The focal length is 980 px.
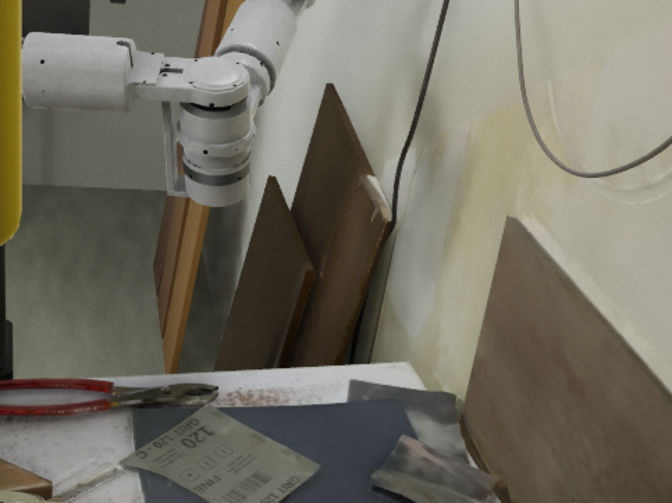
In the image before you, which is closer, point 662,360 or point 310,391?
point 662,360

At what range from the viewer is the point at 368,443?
103.3 cm

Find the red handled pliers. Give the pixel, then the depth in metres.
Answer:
(141, 396), 1.044 metres

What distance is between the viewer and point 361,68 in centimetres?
160.0

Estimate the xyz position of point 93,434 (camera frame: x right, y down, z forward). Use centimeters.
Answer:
(-24.3, 18.4, 99.2)

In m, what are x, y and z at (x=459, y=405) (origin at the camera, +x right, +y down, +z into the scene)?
(0.146, 0.181, 1.146)

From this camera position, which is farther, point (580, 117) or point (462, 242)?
point (462, 242)

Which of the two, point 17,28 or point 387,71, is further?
point 387,71

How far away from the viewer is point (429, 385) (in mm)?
1248

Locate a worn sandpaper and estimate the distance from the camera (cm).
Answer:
(454, 491), 95.7 cm

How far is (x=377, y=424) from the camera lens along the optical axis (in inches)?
41.94

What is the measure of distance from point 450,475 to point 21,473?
0.407m

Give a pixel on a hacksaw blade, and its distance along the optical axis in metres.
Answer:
(105, 474), 0.936 metres

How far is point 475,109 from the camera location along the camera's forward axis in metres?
1.127

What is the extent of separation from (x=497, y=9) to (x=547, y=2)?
0.123 metres

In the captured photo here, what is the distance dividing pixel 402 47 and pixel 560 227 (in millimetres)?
557

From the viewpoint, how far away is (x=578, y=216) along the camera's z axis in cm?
88.4

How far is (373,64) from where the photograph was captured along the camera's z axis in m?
1.531

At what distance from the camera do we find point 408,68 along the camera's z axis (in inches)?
53.77

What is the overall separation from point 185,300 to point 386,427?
5.516ft

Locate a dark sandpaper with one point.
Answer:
[425, 409]
